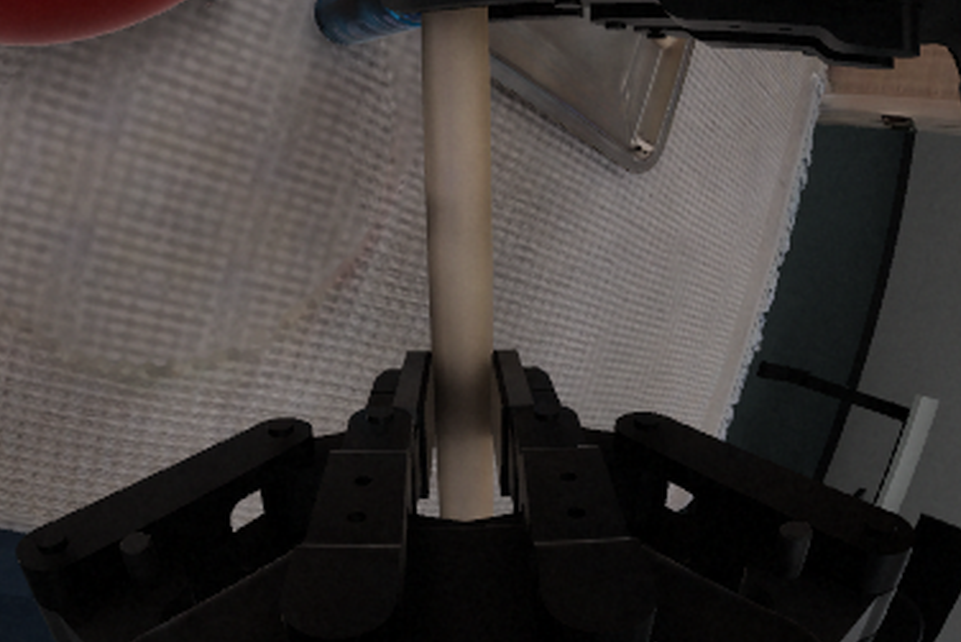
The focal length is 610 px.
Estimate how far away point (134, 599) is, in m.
0.066
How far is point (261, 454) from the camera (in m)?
0.096
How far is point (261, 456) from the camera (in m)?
0.095
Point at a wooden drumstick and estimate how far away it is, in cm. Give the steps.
Position in the image: (443, 65)
Edge pixels: (427, 265), (493, 264)
Apparent span = √((493 − 427)² + (265 − 264)²) = 66 px
Physical span ≈ 1.5 cm
Depth = focal length × physical span ÷ apparent span = 610 × 1.5 ÷ 66 = 13.9 cm
